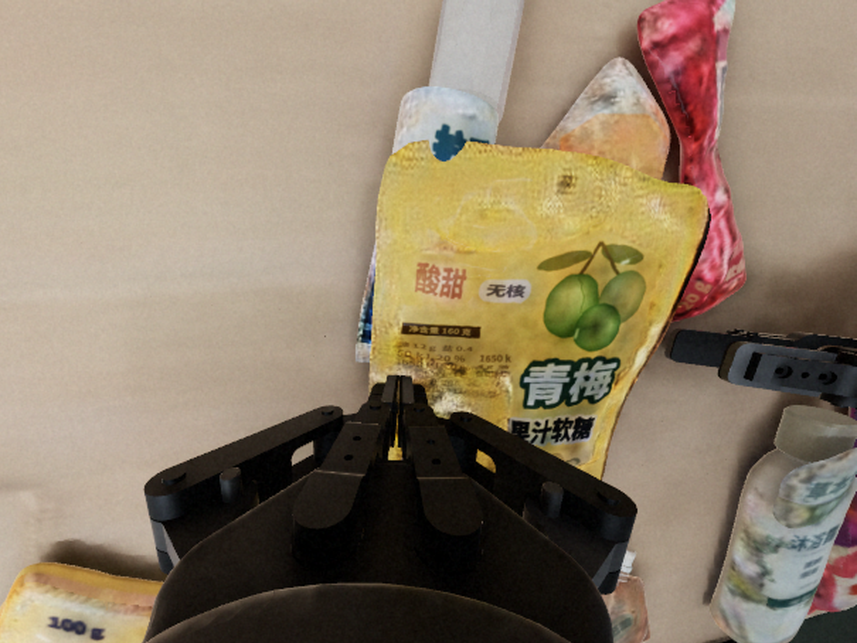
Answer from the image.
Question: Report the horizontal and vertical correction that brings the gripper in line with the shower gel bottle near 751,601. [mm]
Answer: right 307 and down 215

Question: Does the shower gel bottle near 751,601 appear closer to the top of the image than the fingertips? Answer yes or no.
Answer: no

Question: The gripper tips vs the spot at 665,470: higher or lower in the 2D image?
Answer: higher

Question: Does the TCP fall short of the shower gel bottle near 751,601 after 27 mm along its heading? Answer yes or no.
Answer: yes

